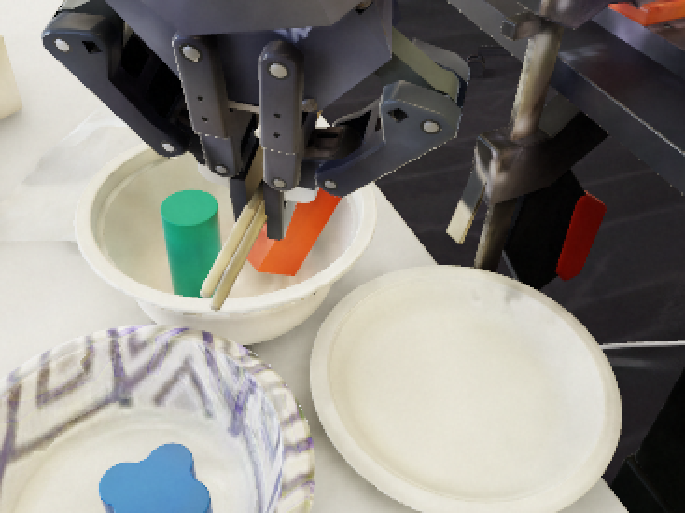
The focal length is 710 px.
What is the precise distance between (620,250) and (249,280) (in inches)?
53.36

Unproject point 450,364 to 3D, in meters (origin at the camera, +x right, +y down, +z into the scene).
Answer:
(0.056, 0.056, 0.372)

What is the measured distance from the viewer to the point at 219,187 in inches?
17.13

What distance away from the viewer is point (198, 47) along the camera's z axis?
0.192 meters

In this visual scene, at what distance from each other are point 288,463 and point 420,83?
0.530ft

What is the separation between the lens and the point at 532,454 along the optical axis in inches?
13.21

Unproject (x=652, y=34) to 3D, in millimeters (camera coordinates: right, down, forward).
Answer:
(144, -103, 325)

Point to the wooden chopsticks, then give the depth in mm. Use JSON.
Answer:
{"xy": [236, 234], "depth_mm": 252}

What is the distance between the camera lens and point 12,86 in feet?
1.698

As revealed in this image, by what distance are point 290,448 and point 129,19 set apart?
0.174 m

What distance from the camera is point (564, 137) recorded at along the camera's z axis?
0.355 metres

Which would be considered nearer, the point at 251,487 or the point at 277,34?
the point at 277,34

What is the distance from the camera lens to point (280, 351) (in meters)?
0.376

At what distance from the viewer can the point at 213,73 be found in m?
0.200

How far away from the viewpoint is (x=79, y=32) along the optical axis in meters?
0.204

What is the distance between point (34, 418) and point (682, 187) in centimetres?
28.9

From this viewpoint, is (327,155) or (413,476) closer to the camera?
(327,155)

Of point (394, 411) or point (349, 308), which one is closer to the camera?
point (394, 411)

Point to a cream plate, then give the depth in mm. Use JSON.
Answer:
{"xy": [517, 400], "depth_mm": 357}
